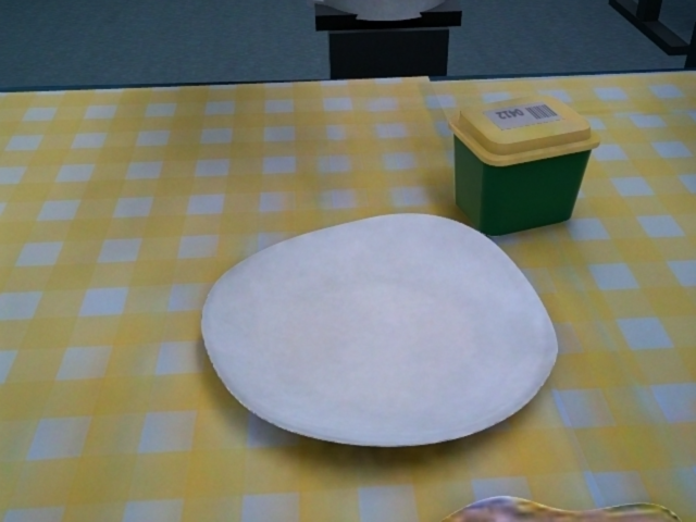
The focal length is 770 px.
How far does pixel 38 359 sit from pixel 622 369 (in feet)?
1.089

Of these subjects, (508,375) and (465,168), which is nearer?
(508,375)

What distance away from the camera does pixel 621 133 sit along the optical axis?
0.662m

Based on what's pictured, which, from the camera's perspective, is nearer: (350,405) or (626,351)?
(350,405)

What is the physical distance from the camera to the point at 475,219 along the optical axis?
54.1 centimetres

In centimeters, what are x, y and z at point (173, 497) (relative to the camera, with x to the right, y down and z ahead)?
(-8.3, 11.2, 36.4)

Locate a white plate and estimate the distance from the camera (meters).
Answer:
(399, 368), 0.430 meters

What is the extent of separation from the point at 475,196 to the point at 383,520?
9.93 inches

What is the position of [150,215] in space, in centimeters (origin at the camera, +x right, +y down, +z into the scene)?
(-14.5, -3.3, 56.5)

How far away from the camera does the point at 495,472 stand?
0.374 m

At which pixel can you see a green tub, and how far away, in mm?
(542, 193), 525 mm

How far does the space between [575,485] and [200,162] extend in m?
0.394

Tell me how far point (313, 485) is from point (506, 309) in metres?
0.165

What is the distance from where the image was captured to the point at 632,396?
1.359ft

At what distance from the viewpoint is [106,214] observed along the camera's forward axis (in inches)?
22.29

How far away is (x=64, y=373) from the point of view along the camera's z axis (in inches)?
17.05

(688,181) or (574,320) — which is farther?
(688,181)

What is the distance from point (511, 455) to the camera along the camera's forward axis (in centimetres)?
38.3

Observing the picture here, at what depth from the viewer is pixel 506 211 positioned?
52.4 cm
